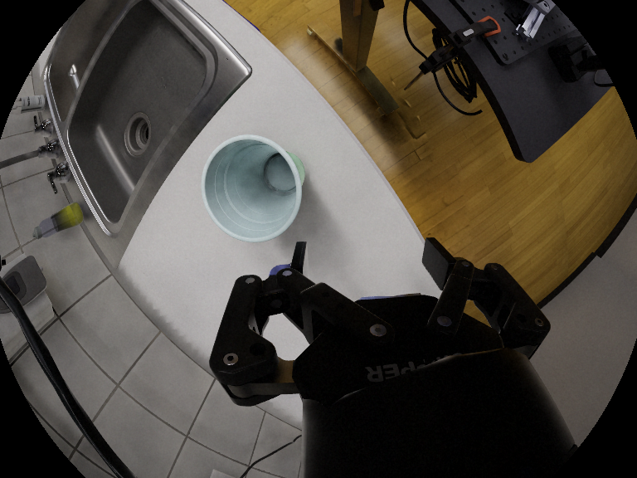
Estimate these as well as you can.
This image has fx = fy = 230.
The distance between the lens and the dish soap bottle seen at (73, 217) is 13.1 inches.
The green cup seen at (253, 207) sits 9.6 inches from the camera.
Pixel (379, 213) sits 11.6 inches from the camera.
